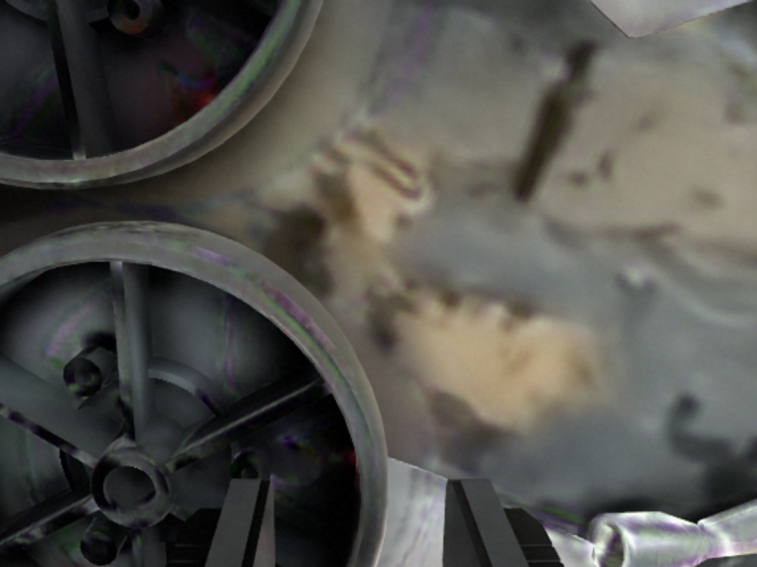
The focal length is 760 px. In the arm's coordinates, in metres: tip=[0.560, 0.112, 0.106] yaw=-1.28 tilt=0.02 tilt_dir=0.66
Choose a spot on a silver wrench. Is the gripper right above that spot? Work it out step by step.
Silver wrench: pixel (630, 549)
Spot straight below the gripper: (355, 441)
Gap right in the picture ≈ 0.070 m
Gap up in the picture ≈ -0.037 m
Picture right, in the arm's axes = (cos(yaw), sin(yaw)) = (cos(-1.28), sin(-1.28)) = (0.287, -0.958)
Picture up, in the arm's axes = (-sin(yaw), cos(yaw)) = (0.958, 0.287)
Move = gap right · picture right + gap up · picture up = 0.070 · (0.287, -0.958) + (-0.037) · (0.958, 0.287) = (-0.015, -0.078) m
New position = tip + move = (0.560, 0.112) + (-0.015, -0.078) = (0.545, 0.034) m
Length of the move = √((-0.015)² + (-0.078)²) = 0.079 m
Lined up (within 0.02 m)? 0.079 ≥ 0.02, so no
